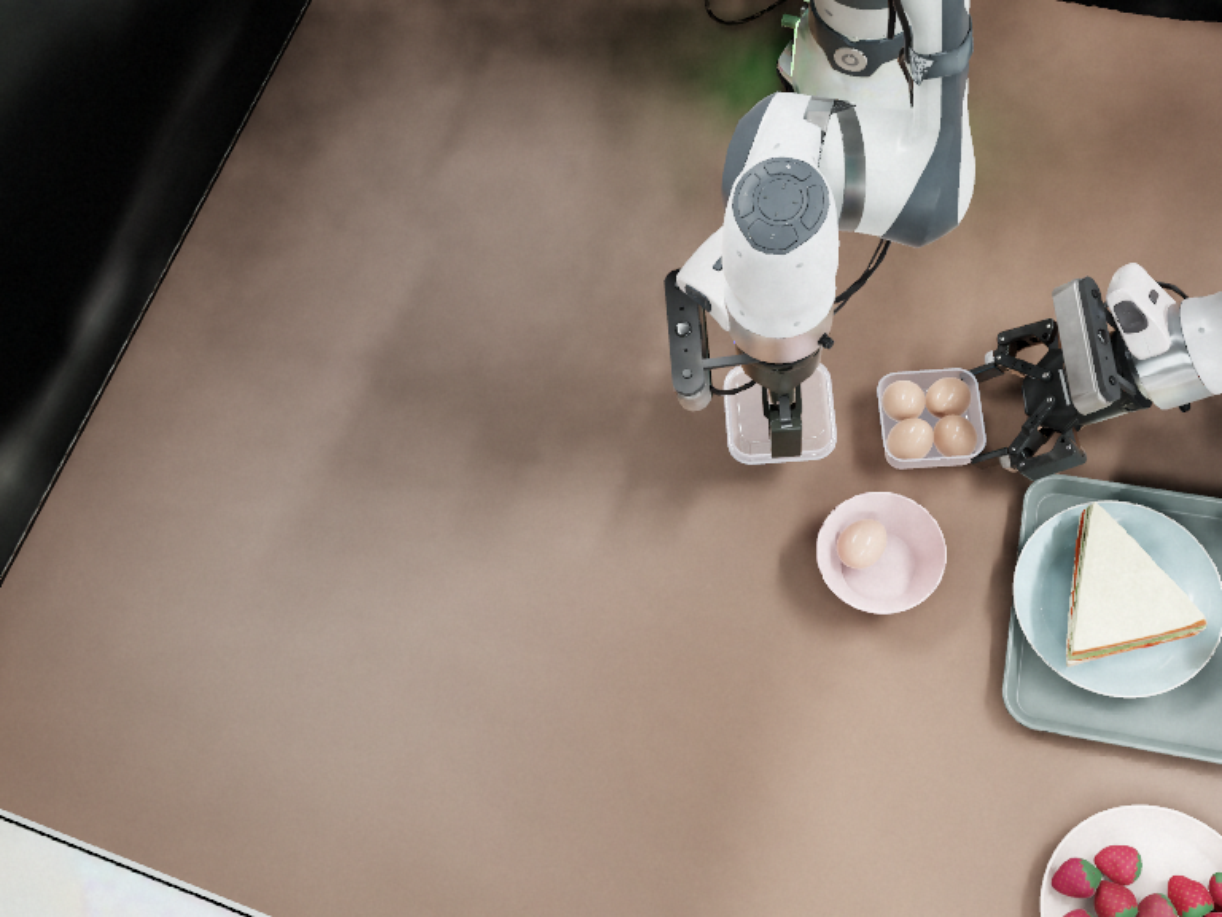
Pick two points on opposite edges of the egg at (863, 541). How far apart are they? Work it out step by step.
Physical size ≈ 5.1 cm
Edge pixels: (843, 562), (881, 524)
Apparent size = √((881 - 843)² + (562 - 524)²) = 54 px
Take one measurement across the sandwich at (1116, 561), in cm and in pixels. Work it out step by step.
Physical size ≈ 12.6 cm
Edge pixels: (1104, 511), (1137, 649)
Apparent size = √((1137 - 1104)² + (649 - 511)²) = 142 px
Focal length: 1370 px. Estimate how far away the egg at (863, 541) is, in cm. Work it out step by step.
Distance from the camera = focal length × physical size / apparent size = 1370 × 5.1 / 54 = 129.4 cm
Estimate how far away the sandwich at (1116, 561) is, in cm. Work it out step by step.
Distance from the camera = focal length × physical size / apparent size = 1370 × 12.6 / 142 = 121.6 cm
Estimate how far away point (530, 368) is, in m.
1.434
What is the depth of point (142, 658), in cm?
136.0
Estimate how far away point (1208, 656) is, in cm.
121.5
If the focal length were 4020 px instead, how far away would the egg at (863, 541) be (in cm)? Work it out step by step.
Distance from the camera = focal length × physical size / apparent size = 4020 × 5.1 / 54 = 379.7 cm
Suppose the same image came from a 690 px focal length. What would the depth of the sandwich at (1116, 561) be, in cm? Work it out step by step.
Distance from the camera = focal length × physical size / apparent size = 690 × 12.6 / 142 = 61.2 cm
